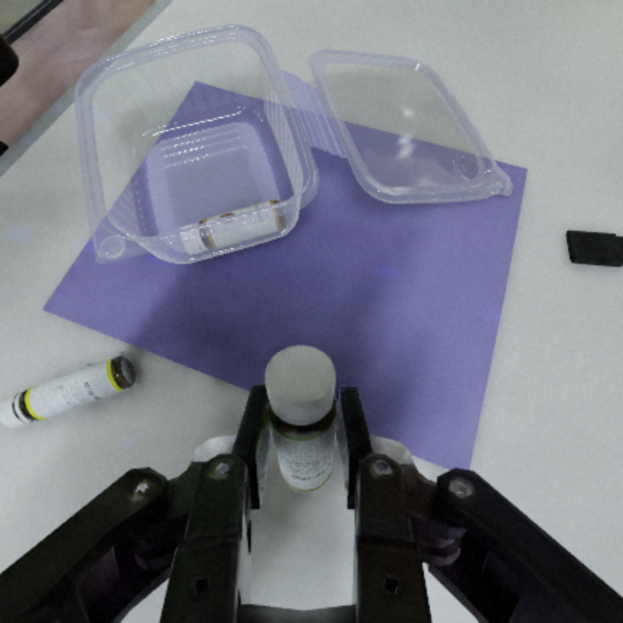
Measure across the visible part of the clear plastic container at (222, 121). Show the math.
Actual size ≈ 32.5 cm
Edges: (81, 170), (451, 92)
Size in the image = √((451 - 81)² + (170 - 92)²) = 378 px
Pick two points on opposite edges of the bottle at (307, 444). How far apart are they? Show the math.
Actual size ≈ 2.2 cm
Edges: (275, 447), (334, 442)
Size in the image = √((334 - 275)² + (447 - 442)²) = 59 px
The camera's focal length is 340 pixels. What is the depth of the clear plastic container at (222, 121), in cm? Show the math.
Depth = focal length × actual size / size in the image = 340 × 32.5 / 378 = 29.2 cm
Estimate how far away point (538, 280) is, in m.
0.26
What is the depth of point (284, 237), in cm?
27.7
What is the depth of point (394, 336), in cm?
24.7
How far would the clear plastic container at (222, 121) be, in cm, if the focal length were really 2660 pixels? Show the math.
Depth = focal length × actual size / size in the image = 2660 × 32.5 / 378 = 228.7 cm
